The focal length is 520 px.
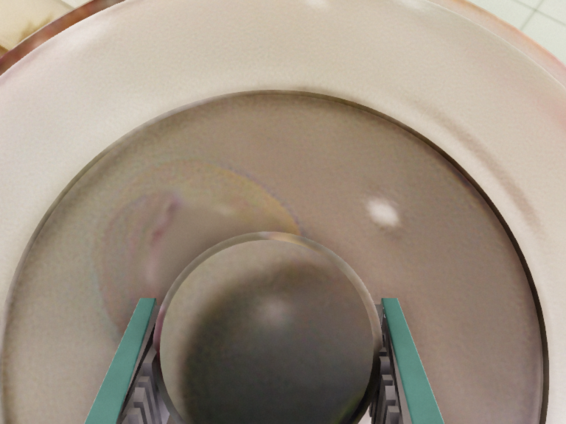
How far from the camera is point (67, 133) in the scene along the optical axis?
0.17 m

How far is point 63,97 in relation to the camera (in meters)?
0.18

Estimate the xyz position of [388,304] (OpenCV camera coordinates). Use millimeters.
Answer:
(26, 23, 131)

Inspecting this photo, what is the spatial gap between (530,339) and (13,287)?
15.3 cm

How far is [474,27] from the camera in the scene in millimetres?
195

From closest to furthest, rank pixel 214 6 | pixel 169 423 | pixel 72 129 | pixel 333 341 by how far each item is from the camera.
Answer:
1. pixel 333 341
2. pixel 169 423
3. pixel 72 129
4. pixel 214 6

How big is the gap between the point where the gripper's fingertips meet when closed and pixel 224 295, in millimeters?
29

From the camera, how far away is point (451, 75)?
0.592 ft

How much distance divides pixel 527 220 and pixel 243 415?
105 millimetres

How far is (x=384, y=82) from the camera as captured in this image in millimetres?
173

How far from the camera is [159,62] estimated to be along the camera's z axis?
179 mm

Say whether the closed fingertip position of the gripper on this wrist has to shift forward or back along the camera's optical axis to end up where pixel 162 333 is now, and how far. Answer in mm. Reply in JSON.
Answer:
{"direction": "back", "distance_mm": 24}

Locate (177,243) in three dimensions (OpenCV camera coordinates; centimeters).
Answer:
(-3.2, 0.9, 15.6)

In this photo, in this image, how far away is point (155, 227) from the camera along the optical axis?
158 mm

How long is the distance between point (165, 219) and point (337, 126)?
0.201 ft

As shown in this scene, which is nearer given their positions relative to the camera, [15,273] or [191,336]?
[191,336]

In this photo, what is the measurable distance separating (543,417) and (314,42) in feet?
0.45

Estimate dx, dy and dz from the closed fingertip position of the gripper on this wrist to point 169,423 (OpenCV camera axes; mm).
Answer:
(-28, 26, 5)

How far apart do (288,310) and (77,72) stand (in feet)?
0.41

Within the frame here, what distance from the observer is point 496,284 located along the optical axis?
0.15 meters

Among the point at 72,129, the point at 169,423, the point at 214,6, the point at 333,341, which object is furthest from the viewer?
the point at 214,6

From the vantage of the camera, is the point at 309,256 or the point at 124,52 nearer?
the point at 309,256

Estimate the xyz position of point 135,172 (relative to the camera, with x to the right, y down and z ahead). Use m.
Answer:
(-0.046, -0.012, 0.163)

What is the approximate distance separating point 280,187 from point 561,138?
100 mm

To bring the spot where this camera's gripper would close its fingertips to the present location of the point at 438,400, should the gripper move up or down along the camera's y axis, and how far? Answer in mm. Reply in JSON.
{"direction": "down", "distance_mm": 20}

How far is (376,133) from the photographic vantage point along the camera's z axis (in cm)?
16.6

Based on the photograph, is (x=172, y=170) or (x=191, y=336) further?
(x=172, y=170)
